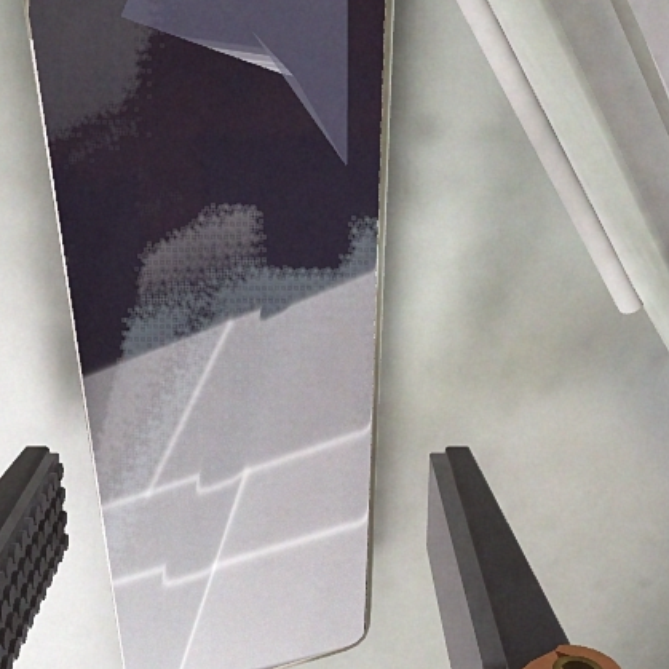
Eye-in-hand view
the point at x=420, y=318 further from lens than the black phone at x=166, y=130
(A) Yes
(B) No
A
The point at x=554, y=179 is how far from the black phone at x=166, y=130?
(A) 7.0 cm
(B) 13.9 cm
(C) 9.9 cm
A
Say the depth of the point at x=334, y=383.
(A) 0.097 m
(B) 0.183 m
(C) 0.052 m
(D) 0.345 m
B
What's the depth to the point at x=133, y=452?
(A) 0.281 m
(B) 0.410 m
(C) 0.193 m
C
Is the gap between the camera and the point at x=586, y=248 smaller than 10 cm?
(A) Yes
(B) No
B
